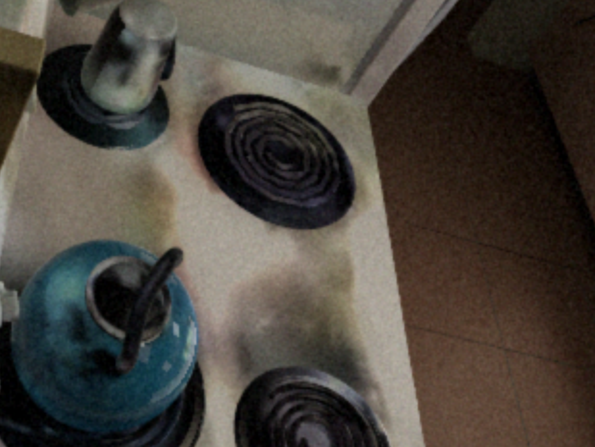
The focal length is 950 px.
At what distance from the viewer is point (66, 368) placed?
88.4cm

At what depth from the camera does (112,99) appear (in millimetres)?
1213

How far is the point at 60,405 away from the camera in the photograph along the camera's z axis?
0.901 m

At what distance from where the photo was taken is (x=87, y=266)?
0.936 m

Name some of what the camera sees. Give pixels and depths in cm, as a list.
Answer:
- blue kettle [110,334]: 89.6 cm
- silver metallic container [147,22]: 115.8 cm

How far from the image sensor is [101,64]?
1189 millimetres

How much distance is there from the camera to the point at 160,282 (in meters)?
0.868

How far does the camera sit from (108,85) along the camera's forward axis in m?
1.200

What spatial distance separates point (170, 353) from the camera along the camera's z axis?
936mm
